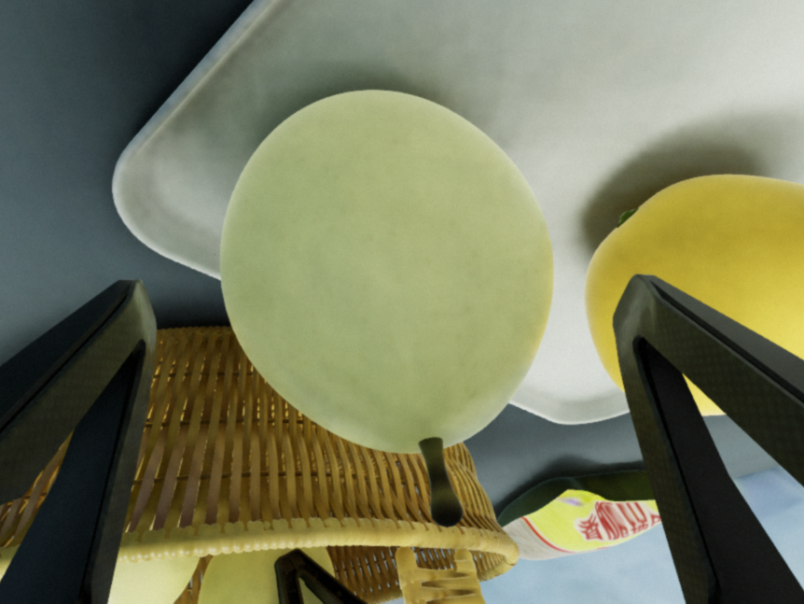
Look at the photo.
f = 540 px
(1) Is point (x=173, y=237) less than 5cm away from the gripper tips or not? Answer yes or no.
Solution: No
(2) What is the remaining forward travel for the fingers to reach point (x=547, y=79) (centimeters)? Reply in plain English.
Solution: Depth-wise, along the approach, point (x=547, y=79) lies in front of the fingers by 5.8cm.
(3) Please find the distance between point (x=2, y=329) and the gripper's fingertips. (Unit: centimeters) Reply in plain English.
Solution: The distance separating point (x=2, y=329) from the fingertips is 16.6cm.
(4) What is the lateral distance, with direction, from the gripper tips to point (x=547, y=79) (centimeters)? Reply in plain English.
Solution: To be in line with point (x=547, y=79), the fingertips should slide 4.3cm to the right.
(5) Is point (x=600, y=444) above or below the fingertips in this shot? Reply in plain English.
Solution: Point (x=600, y=444) appears below the fingertips in the shot.
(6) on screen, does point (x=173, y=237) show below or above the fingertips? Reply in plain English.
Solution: In the photo, point (x=173, y=237) is above the fingertips.
